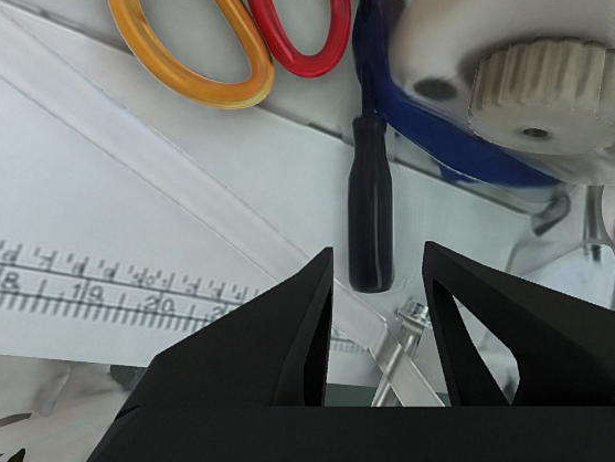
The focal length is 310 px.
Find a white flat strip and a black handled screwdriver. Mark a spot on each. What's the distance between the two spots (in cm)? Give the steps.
White flat strip: pixel (130, 140), depth ≈ 12.3 cm
Black handled screwdriver: pixel (368, 221), depth ≈ 14.5 cm
Difference in the image plane ≈ 10.1 cm
Depth difference = 14.5 - 12.3 = 2.2 cm
Total distance = √(difference in the image plane² + depth difference²) = √(10.1² + 2.2²) = 10.3 cm
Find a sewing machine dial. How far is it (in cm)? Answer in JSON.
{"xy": [528, 95], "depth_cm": 8.4}
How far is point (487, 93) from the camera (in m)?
0.094
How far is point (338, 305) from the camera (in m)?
0.157
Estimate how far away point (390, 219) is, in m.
0.148
